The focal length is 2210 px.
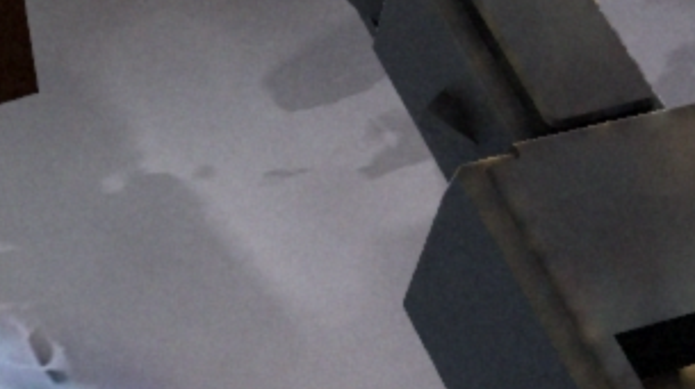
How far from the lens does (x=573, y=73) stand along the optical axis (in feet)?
2.412

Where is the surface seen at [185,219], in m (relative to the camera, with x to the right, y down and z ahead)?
(-0.113, 0.018, 1.546)

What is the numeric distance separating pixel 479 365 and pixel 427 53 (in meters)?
0.122

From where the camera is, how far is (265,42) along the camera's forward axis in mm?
1655

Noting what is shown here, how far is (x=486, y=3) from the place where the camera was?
748 mm

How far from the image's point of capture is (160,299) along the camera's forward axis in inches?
59.10

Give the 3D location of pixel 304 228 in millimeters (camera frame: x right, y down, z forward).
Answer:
(-30, 24, 1540)

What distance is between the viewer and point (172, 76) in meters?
1.633

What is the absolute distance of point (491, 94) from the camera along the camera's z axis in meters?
0.739

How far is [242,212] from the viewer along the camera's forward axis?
5.083 ft

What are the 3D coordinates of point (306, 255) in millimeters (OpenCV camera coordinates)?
(-28, 42, 1525)

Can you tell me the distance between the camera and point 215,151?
1586 millimetres

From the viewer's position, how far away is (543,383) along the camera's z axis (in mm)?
678

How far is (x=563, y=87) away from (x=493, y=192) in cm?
5.6
